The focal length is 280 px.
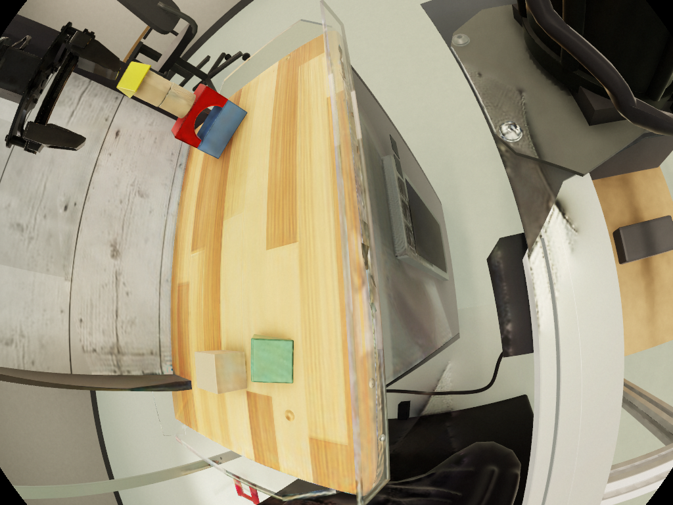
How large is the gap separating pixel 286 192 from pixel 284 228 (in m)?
0.028

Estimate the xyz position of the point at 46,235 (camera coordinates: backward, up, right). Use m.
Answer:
(-0.157, 0.017, -0.278)

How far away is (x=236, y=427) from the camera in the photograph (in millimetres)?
188

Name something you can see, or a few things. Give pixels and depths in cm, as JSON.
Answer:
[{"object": "yellow triangle block", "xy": [126, 86], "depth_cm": 16.3}, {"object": "green triangle block", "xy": [264, 365], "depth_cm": 16.4}, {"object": "blue block", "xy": [224, 127], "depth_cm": 25.3}, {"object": "wooden cylinder", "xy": [177, 103], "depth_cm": 20.5}, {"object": "wooden block", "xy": [229, 378], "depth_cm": 17.6}, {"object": "red arch", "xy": [208, 96], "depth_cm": 22.0}]

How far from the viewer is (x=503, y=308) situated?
12.7cm

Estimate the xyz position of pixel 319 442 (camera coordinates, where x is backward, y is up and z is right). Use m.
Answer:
(-0.148, -0.122, -0.011)

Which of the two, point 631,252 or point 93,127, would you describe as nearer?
point 93,127

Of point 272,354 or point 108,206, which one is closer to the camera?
point 272,354

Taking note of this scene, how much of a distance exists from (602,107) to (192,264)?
1.087ft

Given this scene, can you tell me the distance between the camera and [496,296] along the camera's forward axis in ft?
0.427

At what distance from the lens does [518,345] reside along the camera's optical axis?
0.118 m

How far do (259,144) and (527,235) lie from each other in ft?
0.736

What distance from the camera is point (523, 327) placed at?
11.9cm

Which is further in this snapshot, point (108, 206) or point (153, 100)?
point (108, 206)

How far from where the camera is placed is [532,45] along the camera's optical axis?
0.080 metres

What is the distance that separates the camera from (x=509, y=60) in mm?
98

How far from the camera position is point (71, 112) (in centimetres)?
17.5
